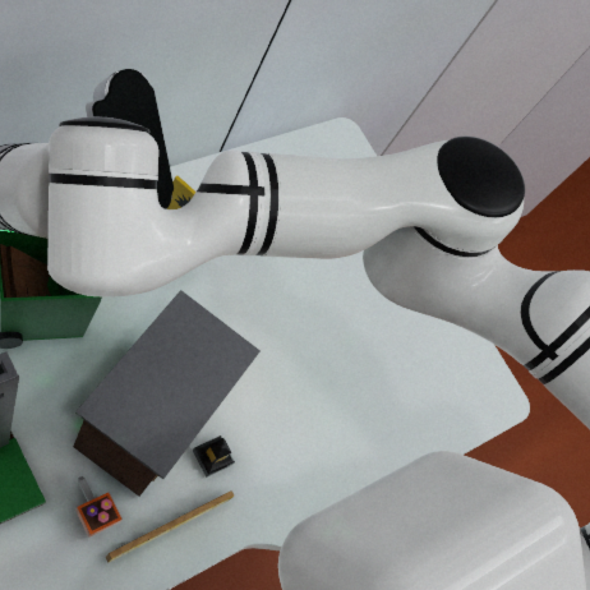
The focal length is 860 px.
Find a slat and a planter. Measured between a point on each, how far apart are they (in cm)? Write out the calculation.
Slat: pixel (120, 552), depth ≈ 88.1 cm
Planter: pixel (92, 511), depth ≈ 87.0 cm
Gap in the image plane ≈ 5.1 cm
Depth gap = 88.1 - 87.0 = 1.1 cm
Distance = √(gap in the image plane² + depth gap²) = √(5.1² + 1.1²) = 5.2 cm
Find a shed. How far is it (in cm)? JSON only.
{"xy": [119, 428], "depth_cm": 82.7}
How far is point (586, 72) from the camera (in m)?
1.617
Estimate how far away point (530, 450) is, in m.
2.033
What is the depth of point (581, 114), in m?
1.803
